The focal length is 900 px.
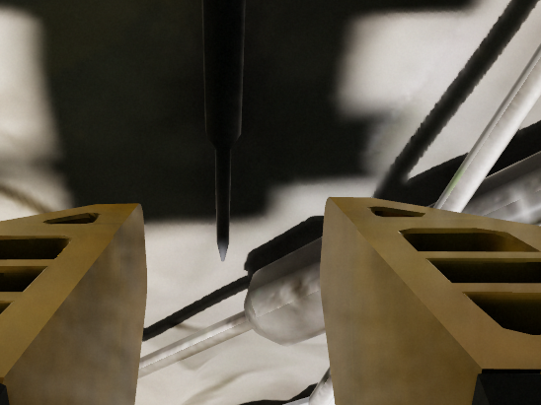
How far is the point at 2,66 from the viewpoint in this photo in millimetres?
151

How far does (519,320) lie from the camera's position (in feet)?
0.239

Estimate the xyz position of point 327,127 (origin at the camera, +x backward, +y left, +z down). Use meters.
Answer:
(-0.168, -0.011, -0.014)

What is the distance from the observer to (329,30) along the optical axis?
148 mm

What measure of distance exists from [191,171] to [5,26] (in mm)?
47

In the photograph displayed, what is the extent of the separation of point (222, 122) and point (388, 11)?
3.3 centimetres

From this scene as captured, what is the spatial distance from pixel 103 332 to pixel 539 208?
0.101 metres

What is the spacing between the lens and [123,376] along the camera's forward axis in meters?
0.100

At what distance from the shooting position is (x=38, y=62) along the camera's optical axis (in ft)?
0.493

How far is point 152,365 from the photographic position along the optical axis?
0.696 ft

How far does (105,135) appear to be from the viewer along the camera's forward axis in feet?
0.541

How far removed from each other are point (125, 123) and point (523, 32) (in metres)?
0.070

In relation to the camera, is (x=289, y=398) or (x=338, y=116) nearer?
(x=338, y=116)

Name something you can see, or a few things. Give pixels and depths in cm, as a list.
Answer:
- small dark pick [222, 104]: 15.0 cm

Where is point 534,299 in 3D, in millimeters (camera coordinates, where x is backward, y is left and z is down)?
(-72, -21, 8)

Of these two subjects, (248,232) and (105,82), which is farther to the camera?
(248,232)

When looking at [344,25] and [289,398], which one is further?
[289,398]

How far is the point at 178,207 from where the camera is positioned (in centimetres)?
18.3
